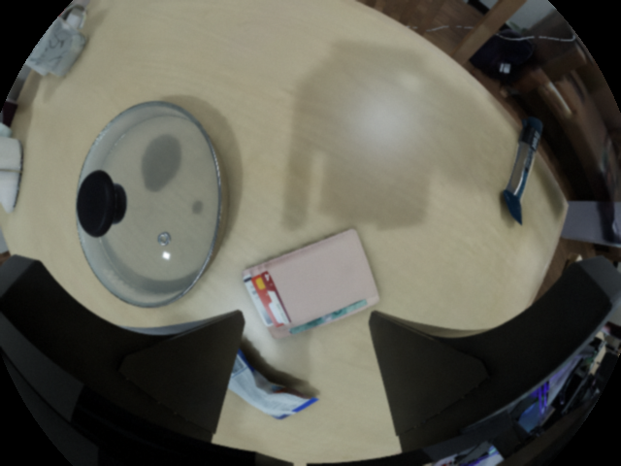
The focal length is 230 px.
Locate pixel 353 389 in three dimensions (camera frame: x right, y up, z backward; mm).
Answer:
(51, -186, -225)

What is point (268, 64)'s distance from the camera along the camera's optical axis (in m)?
0.19

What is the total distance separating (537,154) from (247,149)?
1.264 feet

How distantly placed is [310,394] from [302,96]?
32.4cm

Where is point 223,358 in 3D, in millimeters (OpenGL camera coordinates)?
(-40, -58, -90)

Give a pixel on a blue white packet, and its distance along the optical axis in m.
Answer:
(275,399), 0.199 m

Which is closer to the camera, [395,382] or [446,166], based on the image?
[395,382]

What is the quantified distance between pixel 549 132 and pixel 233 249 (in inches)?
72.13

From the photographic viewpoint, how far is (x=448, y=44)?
87.9 cm

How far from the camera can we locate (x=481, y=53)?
77.5 centimetres

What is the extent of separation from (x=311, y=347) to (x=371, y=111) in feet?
0.80

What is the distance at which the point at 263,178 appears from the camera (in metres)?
0.20

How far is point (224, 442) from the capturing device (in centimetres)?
23.7

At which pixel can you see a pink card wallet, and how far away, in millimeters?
(328, 288), 198 millimeters

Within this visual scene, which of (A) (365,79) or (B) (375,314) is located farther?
(A) (365,79)

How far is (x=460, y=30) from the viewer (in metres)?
0.86

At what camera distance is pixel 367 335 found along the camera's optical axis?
21.8 centimetres

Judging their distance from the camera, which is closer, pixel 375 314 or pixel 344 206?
pixel 375 314

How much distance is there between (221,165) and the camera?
18.9cm

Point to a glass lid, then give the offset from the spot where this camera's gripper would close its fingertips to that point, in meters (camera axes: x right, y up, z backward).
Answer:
(128, 240), offset (-0.153, 0.042, -0.029)
